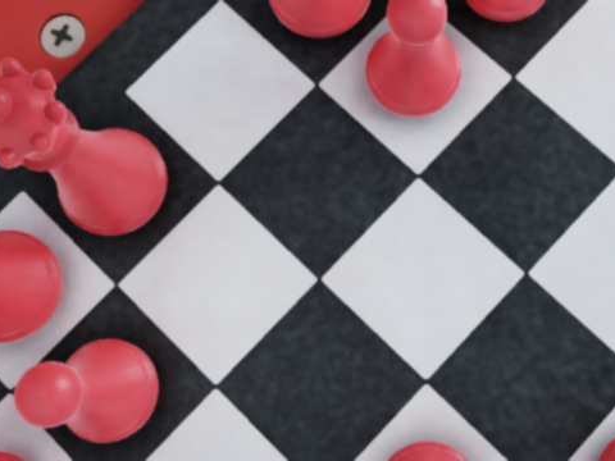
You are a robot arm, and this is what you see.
For the red pawn at (128, 386), the width is 1.3 centimeters.
The real-world distance between the red queen at (98, 192) and the red pawn at (128, 386) is approximately 2.7 centimeters.
